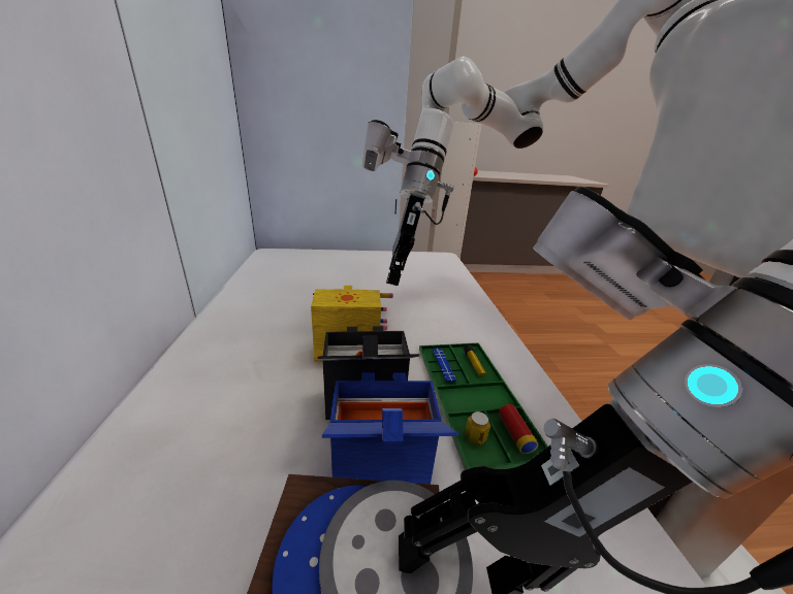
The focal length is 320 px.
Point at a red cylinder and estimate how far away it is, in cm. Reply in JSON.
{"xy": [519, 438], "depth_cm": 37.8}
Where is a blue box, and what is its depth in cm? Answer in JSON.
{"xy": [366, 429], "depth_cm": 25.4}
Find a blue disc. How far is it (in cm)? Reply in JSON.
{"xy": [303, 552], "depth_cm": 19.7}
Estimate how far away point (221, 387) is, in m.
0.450
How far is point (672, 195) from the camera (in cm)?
38.1
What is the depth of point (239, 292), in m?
0.702
